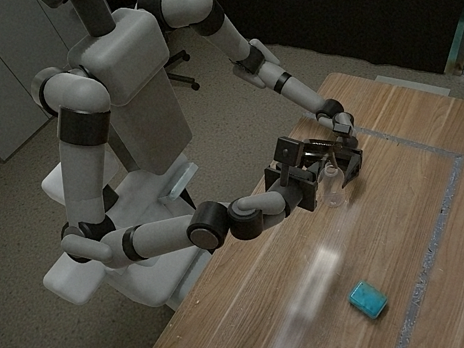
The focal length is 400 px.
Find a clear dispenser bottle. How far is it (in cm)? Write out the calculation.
Location: (334, 181)
Edge pixels: (319, 184), (342, 183)
Size in the image = sqrt((342 - 319)^2 + (184 - 183)^2) = 23 px
Actual size: about 5.5 cm
Distance from the camera = focal length * actual size / size in the image = 400 * 5.5 / 23 = 95.7 cm
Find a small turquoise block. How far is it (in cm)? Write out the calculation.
Location: (374, 298)
Edge pixels: (360, 309), (375, 289)
Size in the image = sqrt((375 - 360)^2 + (309 - 289)^2) = 25 px
Actual size: about 5.4 cm
Distance from the camera = focal length * actual size / size in the image = 400 * 5.4 / 25 = 86.4 cm
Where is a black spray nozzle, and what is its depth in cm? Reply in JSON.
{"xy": [315, 154], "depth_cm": 76.2}
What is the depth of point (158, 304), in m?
1.20
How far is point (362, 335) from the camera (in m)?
0.84
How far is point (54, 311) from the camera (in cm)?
194.0
